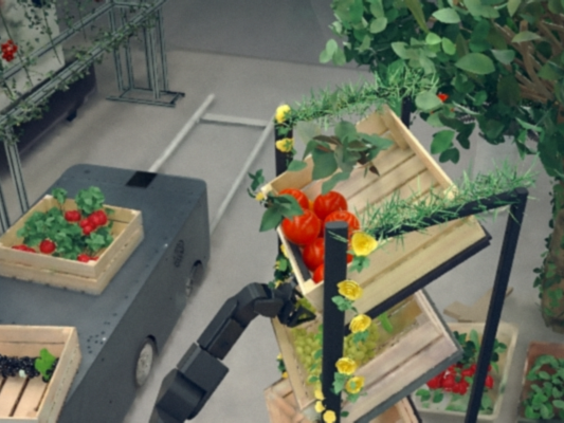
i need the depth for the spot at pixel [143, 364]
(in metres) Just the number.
2.78

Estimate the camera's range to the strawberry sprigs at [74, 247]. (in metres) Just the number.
2.67

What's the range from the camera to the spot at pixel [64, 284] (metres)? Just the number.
2.64

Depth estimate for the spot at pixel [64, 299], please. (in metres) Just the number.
2.59

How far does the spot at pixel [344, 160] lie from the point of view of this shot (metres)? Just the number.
1.54

